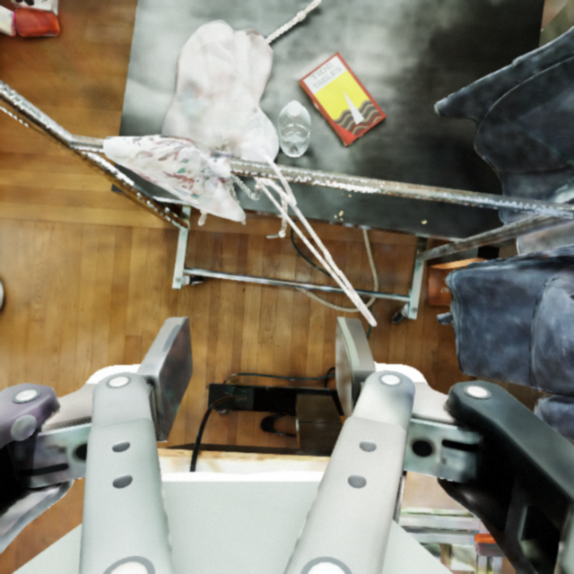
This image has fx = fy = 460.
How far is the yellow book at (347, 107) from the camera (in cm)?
102.2
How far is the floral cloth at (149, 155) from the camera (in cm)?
61.1
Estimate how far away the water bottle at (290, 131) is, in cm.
90.5
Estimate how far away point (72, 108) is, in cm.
149.5
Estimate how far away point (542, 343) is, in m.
0.539
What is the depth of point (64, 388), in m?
1.483
